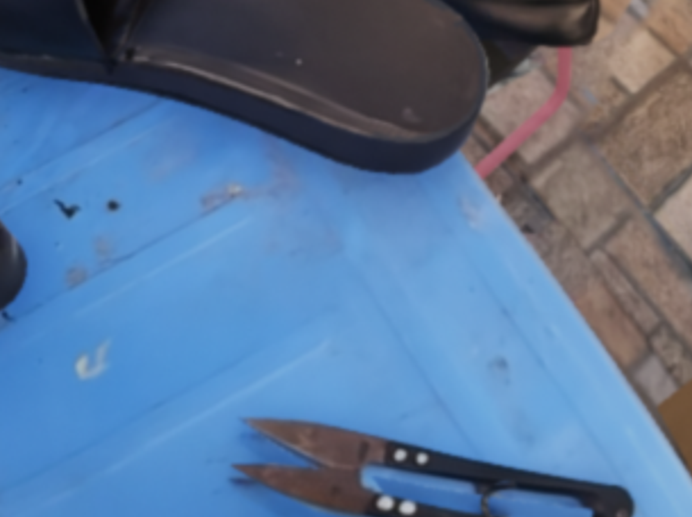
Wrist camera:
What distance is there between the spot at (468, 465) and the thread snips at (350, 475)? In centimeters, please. Close to 3.9 centimeters.
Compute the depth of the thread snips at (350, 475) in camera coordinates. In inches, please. It's about 8.2 inches away.
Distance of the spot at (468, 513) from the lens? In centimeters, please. 20.4 centimeters or so.
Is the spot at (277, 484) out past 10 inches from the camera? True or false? false
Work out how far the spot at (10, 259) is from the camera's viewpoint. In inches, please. 8.4 inches, roughly.
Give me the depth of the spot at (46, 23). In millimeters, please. Approximately 224 millimeters.
